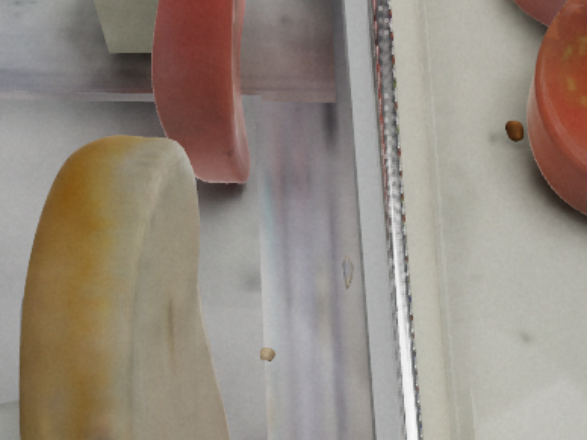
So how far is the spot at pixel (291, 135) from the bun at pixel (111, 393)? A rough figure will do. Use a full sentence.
The direct distance between the spot at pixel (291, 135) and the bun at pixel (111, 393) works out to 0.16 m.
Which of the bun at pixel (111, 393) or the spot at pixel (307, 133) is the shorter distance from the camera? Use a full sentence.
Comparing the bun at pixel (111, 393) with the spot at pixel (307, 133), the nearer to the camera is the bun at pixel (111, 393).
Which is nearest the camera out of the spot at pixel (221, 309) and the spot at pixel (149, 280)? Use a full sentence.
Out of the spot at pixel (221, 309) and the spot at pixel (149, 280), closest to the camera is the spot at pixel (149, 280).
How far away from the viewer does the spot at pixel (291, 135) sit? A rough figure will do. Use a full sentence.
Along the camera's viewing axis, the spot at pixel (291, 135) is 0.54 m out.
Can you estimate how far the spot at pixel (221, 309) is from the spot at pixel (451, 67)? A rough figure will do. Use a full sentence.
Going straight from the spot at pixel (451, 67) to the spot at pixel (221, 309) covers 0.07 m.
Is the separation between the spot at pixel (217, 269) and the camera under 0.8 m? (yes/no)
Yes.
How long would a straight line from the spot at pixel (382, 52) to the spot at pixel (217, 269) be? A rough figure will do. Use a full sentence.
The distance of the spot at pixel (382, 52) from the spot at pixel (217, 269) is about 0.05 m.
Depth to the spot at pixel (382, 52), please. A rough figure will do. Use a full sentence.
The range from the camera to the spot at pixel (382, 52) is 0.52 m.
